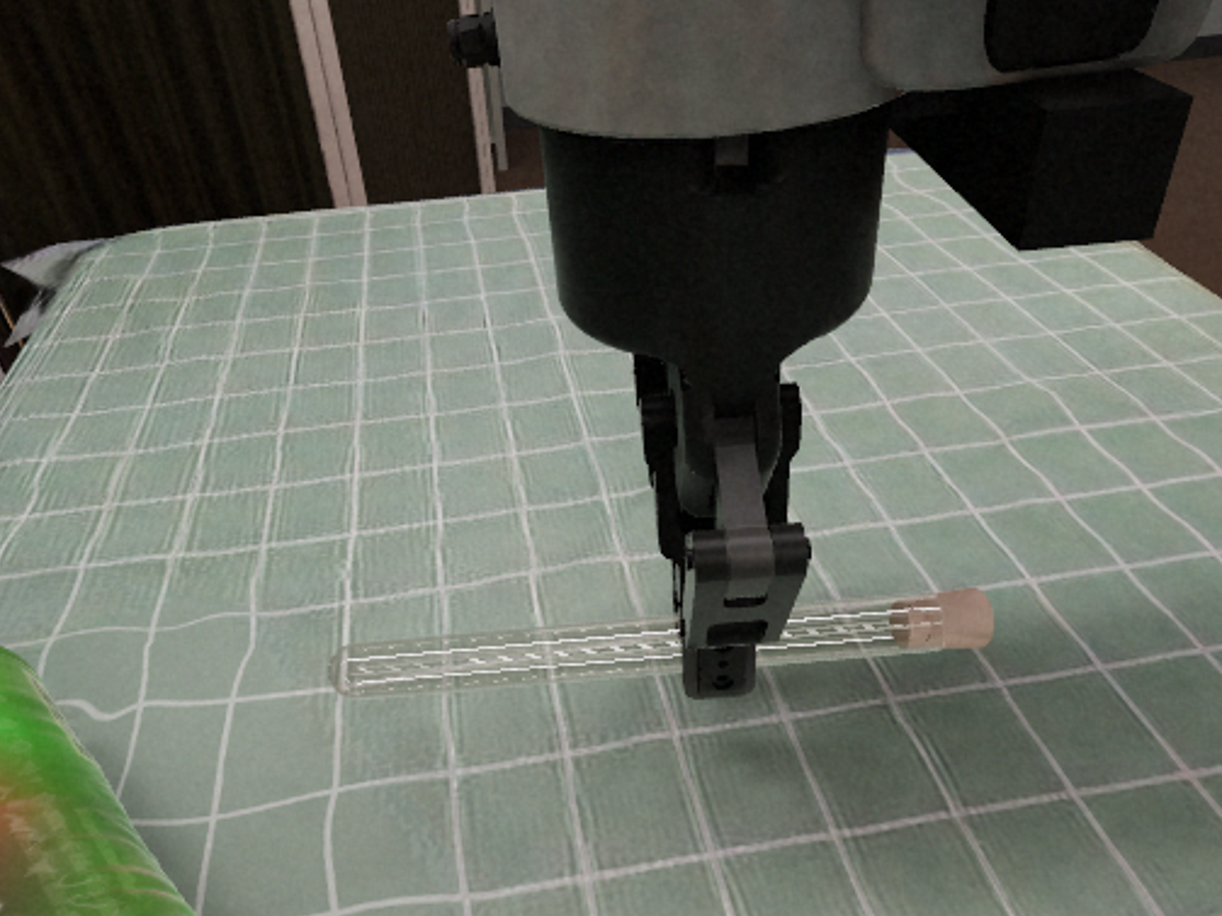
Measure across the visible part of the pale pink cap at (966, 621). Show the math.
Actual span ≈ 1.9 cm
Opposite edges: (962, 588), (970, 648)
Span in pixels = √((970 − 962)² + (648 − 588)²) = 61 px
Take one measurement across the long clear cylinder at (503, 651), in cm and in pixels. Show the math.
Actual span ≈ 1.9 cm
Opposite edges: (502, 629), (507, 687)
Span in pixels = √((507 − 502)² + (687 − 629)²) = 58 px
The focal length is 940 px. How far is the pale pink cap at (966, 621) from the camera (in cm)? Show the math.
Distance from the camera = focal length × actual span ÷ span in pixels = 940 × 1.9 ÷ 61 = 29.3 cm
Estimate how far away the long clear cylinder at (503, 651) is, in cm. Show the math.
Distance from the camera = focal length × actual span ÷ span in pixels = 940 × 1.9 ÷ 58 = 30.8 cm
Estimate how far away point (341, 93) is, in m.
1.02
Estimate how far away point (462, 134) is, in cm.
145.7
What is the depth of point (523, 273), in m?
0.63
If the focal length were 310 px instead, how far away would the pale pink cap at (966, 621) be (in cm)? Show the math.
Distance from the camera = focal length × actual span ÷ span in pixels = 310 × 1.9 ÷ 61 = 9.7 cm
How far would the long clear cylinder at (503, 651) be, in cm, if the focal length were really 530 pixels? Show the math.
Distance from the camera = focal length × actual span ÷ span in pixels = 530 × 1.9 ÷ 58 = 17.4 cm
